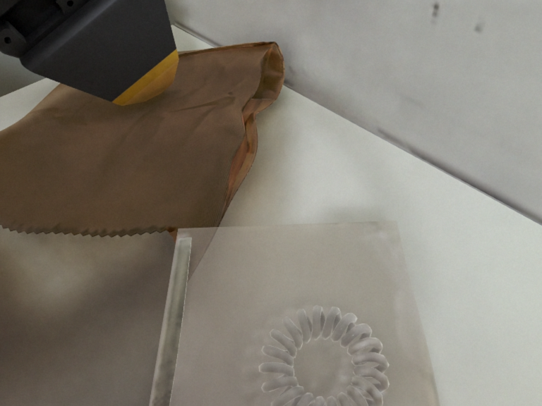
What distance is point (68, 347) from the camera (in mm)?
168

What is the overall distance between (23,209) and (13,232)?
5.8 cm

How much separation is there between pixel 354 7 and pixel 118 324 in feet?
0.586

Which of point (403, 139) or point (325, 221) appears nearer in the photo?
point (325, 221)

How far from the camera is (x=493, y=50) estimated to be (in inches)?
6.96

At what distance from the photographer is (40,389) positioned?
6.19 inches

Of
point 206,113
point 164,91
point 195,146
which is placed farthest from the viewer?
point 164,91

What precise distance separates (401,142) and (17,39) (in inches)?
7.17

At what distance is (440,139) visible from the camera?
0.219 metres

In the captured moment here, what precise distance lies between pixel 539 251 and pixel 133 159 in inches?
6.98

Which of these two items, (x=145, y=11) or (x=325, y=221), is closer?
(x=145, y=11)

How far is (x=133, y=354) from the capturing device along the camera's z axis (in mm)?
165

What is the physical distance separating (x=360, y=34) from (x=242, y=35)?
3.79 inches

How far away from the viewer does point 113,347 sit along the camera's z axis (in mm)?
167

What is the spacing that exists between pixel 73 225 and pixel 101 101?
97 mm

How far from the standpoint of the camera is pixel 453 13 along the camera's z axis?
181 mm

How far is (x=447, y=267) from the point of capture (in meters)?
0.188

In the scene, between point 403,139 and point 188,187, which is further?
point 403,139

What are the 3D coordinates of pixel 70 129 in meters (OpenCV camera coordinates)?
(-0.091, -0.034, 0.202)

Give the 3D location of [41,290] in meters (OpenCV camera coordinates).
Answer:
(-0.096, 0.036, 0.185)

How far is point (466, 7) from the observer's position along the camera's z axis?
0.576 ft

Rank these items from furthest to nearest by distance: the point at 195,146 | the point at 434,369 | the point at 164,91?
the point at 164,91, the point at 195,146, the point at 434,369

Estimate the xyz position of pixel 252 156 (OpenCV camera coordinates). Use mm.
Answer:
(-8, -21, 200)
